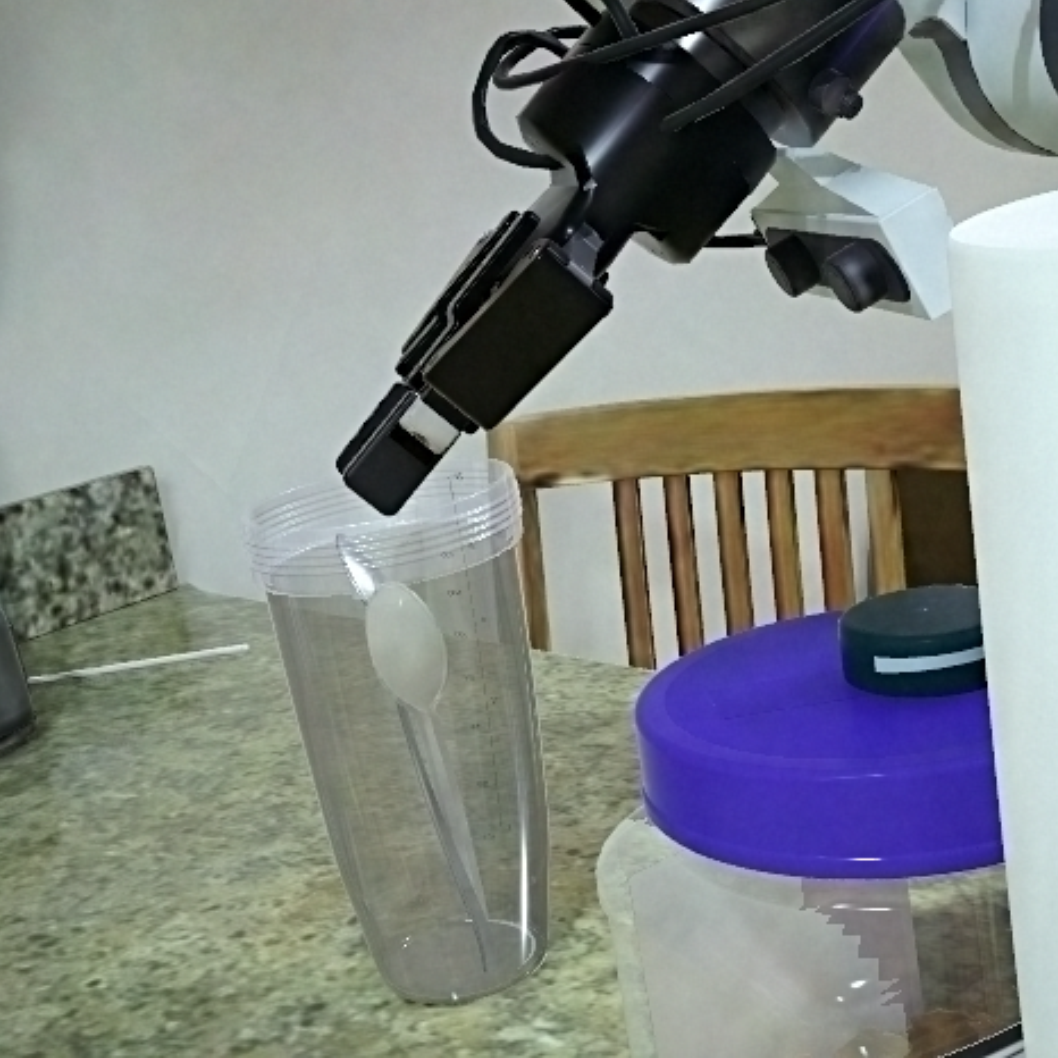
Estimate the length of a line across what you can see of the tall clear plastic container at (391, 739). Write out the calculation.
True size ~ 8.6 cm
Endpoints: (304, 753), (537, 717)
Size in pixels = sqrt((537 - 304)**2 + (753 - 717)**2) = 236 px
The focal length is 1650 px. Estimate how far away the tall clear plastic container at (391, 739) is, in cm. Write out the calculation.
Depth = focal length * true size / size in pixels = 1650 * 8.6 / 236 = 60.1 cm
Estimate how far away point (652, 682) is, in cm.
40.1
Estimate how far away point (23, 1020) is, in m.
0.659
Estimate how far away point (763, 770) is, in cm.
33.8
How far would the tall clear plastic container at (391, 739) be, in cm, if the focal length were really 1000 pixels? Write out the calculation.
Depth = focal length * true size / size in pixels = 1000 * 8.6 / 236 = 36.4 cm
